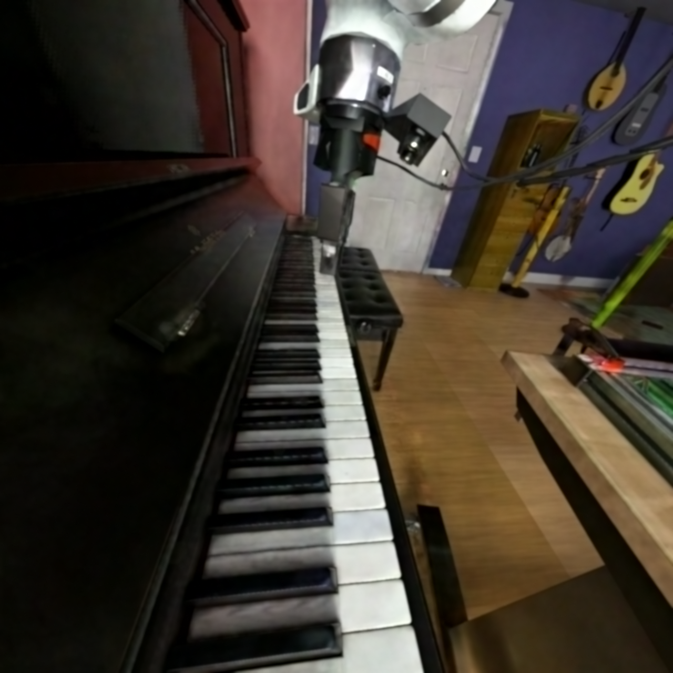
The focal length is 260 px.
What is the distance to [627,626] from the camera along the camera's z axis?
0.28m

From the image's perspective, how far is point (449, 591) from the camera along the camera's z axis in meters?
0.67

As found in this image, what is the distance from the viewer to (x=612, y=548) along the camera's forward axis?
11.81 inches

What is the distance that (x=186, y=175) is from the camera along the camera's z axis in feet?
1.07

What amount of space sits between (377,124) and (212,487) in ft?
1.29

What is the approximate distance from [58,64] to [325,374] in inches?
15.71

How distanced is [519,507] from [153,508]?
4.205 feet

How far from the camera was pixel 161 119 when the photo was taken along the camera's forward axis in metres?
0.39

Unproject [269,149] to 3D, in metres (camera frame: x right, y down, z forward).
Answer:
(-0.268, -0.756, 1.042)

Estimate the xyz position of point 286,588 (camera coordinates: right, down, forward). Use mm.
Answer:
(-34, 172, 176)

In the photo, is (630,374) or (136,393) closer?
(136,393)

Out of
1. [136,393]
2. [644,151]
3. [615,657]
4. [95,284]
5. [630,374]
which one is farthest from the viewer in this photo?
[630,374]

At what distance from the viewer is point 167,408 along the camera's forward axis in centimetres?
18.6

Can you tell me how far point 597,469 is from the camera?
29.4cm

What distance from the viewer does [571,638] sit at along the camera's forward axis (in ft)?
1.10

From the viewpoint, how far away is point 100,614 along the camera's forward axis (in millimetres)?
111

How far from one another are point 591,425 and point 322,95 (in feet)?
1.69

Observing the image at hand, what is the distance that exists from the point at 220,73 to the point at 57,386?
83.5 cm

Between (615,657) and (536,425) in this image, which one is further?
(536,425)

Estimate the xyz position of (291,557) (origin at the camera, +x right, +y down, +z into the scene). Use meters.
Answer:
(-0.035, 0.170, 0.200)

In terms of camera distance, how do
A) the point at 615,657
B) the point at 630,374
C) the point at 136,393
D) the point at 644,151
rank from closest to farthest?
the point at 136,393 < the point at 644,151 < the point at 615,657 < the point at 630,374

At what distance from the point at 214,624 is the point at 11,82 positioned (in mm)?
412
